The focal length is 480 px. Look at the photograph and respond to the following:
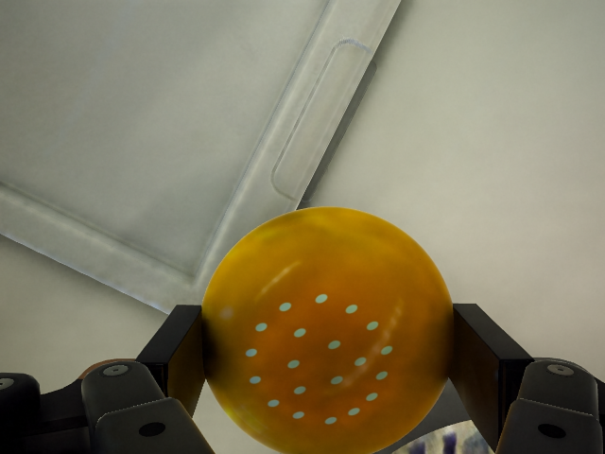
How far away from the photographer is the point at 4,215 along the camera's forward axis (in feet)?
0.624

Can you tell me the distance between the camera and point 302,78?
0.187 m

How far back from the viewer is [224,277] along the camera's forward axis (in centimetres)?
12.7

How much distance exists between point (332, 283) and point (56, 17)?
158mm

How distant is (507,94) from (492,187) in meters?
0.039

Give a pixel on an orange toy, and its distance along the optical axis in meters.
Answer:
[351,339], 0.119 meters

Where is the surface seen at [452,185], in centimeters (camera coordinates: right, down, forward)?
(6.3, -1.7, 20.3)

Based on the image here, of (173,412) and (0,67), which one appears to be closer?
(173,412)

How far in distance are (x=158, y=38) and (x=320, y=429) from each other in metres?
0.156

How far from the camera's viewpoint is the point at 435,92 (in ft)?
0.654

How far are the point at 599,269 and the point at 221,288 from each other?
0.170 metres

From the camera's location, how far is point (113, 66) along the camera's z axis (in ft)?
0.626

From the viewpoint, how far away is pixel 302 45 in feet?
0.628

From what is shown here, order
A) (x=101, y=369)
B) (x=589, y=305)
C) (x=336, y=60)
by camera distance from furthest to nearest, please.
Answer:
(x=589, y=305)
(x=336, y=60)
(x=101, y=369)

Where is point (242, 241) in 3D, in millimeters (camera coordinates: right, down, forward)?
(-16, 4, 130)

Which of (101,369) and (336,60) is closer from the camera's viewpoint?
(101,369)

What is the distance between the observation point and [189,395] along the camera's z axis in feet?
0.381

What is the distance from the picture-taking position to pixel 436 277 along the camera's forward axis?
0.421ft
